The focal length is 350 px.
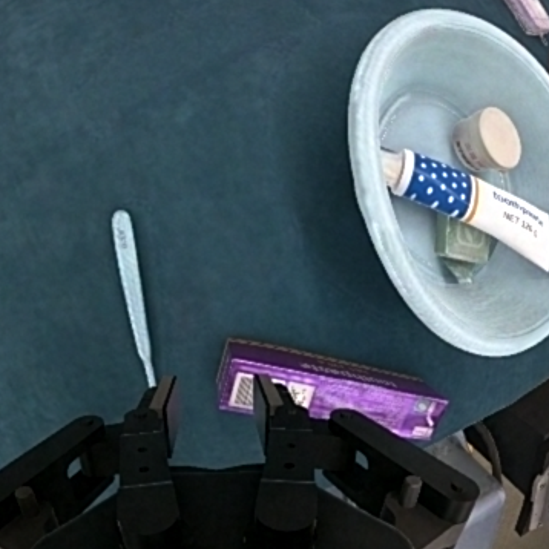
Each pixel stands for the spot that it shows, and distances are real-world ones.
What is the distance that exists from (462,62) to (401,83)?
2.41 inches

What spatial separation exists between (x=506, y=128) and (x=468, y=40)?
0.083 m

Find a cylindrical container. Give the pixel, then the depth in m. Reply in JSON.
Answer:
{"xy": [465, 149], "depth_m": 0.266}

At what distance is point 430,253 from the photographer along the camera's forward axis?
285 mm

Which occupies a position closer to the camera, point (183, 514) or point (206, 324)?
point (183, 514)

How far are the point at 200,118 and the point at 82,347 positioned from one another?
8.01 inches

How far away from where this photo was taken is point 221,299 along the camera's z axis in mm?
260

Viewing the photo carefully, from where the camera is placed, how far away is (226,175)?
25.3 centimetres

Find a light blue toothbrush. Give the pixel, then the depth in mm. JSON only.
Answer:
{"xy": [137, 316], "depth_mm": 241}

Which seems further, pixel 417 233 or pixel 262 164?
pixel 417 233

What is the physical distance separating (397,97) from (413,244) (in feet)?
0.428

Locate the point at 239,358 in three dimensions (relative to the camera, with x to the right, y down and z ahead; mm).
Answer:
(-22, 54, 219)

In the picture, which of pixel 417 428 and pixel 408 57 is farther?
pixel 417 428

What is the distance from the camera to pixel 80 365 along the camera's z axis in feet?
0.797

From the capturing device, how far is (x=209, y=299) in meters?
0.259

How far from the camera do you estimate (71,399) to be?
243mm

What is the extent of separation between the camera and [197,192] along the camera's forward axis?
0.819 feet

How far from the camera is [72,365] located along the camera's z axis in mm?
241

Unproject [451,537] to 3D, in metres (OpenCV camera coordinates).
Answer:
(0.049, 0.062, 0.062)
